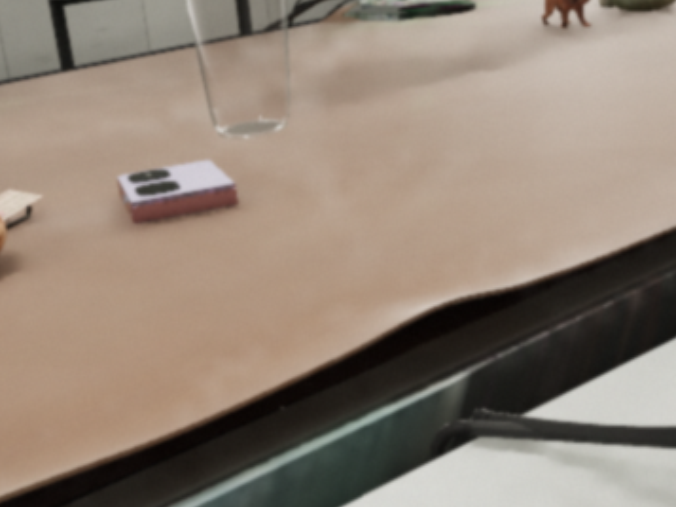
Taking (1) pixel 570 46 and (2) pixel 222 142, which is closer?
(2) pixel 222 142

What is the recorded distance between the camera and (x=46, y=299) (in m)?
0.50

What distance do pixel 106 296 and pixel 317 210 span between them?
16.9cm

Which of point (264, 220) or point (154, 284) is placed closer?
point (154, 284)

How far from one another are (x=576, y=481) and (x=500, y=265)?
16.7 cm

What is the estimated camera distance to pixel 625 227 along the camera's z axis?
19.91 inches

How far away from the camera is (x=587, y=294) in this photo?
17.99 inches

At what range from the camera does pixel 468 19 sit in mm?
1535

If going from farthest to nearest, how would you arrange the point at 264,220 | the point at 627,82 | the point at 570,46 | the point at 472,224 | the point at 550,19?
the point at 550,19
the point at 570,46
the point at 627,82
the point at 264,220
the point at 472,224

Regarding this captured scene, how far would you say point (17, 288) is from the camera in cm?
52.4

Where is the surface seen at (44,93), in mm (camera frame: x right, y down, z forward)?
(-410, -224, 1256)

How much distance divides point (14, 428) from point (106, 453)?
8.0 centimetres

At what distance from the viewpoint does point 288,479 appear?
1.108 feet

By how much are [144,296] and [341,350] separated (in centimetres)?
17.0

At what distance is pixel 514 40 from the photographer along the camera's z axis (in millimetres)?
1258

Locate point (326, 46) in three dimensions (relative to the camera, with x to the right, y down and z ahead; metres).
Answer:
(-0.018, -0.317, 1.412)

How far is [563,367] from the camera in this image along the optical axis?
0.43m
